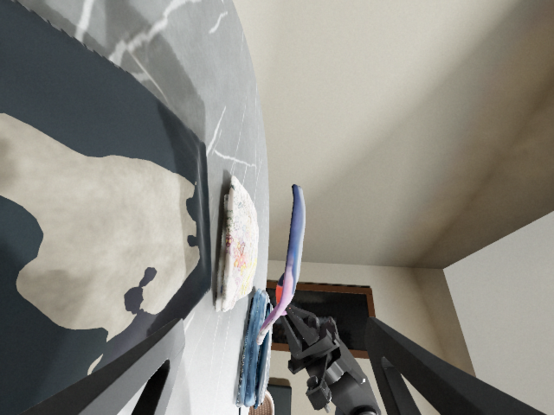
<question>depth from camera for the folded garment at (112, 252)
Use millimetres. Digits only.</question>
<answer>141</answer>
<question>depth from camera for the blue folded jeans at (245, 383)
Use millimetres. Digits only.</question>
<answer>647</answer>
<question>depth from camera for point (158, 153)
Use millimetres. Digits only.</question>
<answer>195</answer>
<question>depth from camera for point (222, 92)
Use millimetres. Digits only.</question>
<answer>472</answer>
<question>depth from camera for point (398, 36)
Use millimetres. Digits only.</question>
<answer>1099</answer>
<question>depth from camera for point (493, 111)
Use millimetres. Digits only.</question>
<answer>1390</answer>
